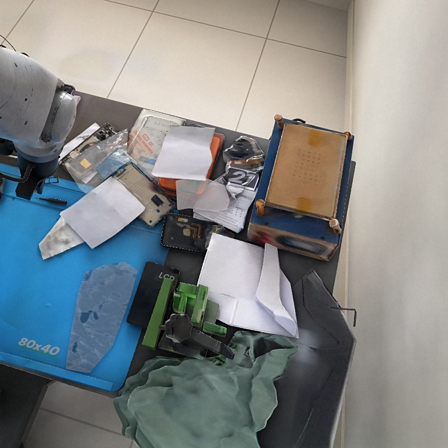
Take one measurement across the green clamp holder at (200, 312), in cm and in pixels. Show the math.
Physical size ≈ 12.3 cm
Edges: (187, 355), (201, 284)
Apparent size = √((201 − 187)² + (355 − 284)²) = 72 px
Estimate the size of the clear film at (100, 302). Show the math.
Physical size ≈ 20.0 cm
Edges: (78, 371), (114, 263)
Apparent size = √((114 − 78)² + (371 − 263)²) = 114 px
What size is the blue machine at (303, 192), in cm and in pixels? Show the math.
Physical size ≈ 25.5 cm
Edges: (290, 251), (319, 127)
Apparent size = √((319 − 290)² + (251 − 127)²) = 127 px
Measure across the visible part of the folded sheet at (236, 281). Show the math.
Physical size ≈ 17.5 cm
Edges: (200, 275), (292, 292)
Apparent size = √((292 − 200)² + (292 − 275)²) = 94 px
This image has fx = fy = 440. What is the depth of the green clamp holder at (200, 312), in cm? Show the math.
Depth = focal length × physical size ÷ apparent size = 440 × 12.3 ÷ 72 = 75.2 cm
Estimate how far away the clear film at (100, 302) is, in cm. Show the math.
Depth = focal length × physical size ÷ apparent size = 440 × 20.0 ÷ 114 = 77.2 cm
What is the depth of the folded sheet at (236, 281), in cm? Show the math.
Depth = focal length × physical size ÷ apparent size = 440 × 17.5 ÷ 94 = 81.9 cm
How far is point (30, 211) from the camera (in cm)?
88.5
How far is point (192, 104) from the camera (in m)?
2.042
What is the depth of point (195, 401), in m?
0.708
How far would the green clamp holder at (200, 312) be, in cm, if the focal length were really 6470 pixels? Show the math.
Depth = focal length × physical size ÷ apparent size = 6470 × 12.3 ÷ 72 = 1105.3 cm
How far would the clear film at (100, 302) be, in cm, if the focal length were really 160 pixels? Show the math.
Depth = focal length × physical size ÷ apparent size = 160 × 20.0 ÷ 114 = 28.1 cm
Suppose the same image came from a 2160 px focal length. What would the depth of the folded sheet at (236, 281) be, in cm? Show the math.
Depth = focal length × physical size ÷ apparent size = 2160 × 17.5 ÷ 94 = 402.1 cm
